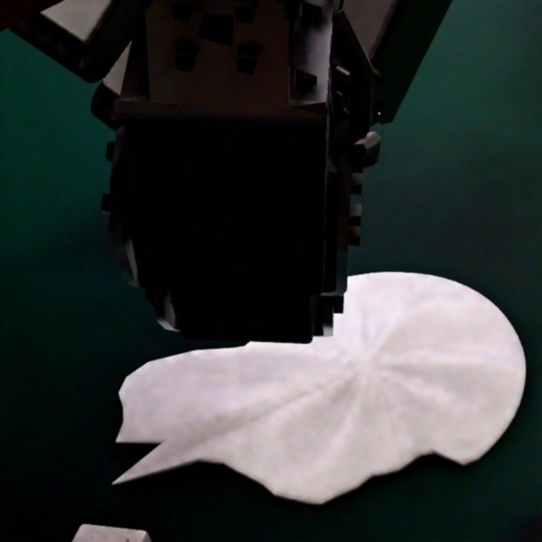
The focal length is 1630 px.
Looking at the point at (218,179) and the point at (503,539), what sits nearer the lens is the point at (218,179).
The z-distance from the camera to the point at (325,47) is 27.2 cm.
Of the two, the point at (339,220) and the point at (191,446), the one nearest the camera is the point at (339,220).
The white cloth seen at (423,376) lies at roughly 40.8 cm from the camera.
As the crow flies, the point at (462,319) to the white cloth seen at (423,376) is 2.3 cm.
distance from the point at (503,539) to the point at (339,220) is roughly 11.3 cm
